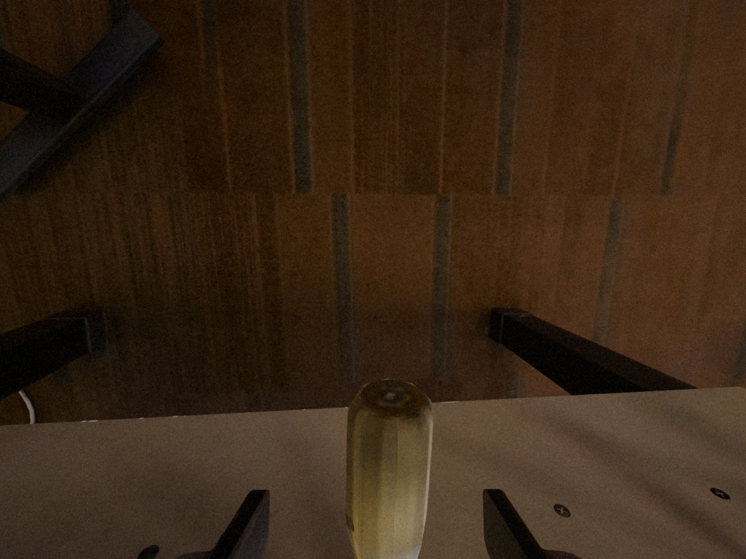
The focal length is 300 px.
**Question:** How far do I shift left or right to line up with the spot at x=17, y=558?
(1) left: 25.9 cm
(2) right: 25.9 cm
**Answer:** (1)

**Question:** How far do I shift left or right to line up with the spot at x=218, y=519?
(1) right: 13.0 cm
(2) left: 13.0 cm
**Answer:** (2)

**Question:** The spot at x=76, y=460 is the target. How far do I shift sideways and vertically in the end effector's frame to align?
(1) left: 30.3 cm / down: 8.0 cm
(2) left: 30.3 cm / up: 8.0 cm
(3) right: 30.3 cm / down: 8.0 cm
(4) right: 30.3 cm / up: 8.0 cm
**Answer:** (1)

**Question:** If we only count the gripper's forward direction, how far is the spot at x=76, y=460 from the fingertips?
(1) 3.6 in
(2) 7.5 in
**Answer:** (2)

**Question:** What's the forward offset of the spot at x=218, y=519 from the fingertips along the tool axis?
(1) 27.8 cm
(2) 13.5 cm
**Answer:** (2)

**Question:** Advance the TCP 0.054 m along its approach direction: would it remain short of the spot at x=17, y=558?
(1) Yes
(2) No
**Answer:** (1)

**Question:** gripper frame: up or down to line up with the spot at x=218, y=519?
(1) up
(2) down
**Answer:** (2)

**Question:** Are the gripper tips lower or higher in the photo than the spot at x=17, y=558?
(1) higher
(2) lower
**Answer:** (1)

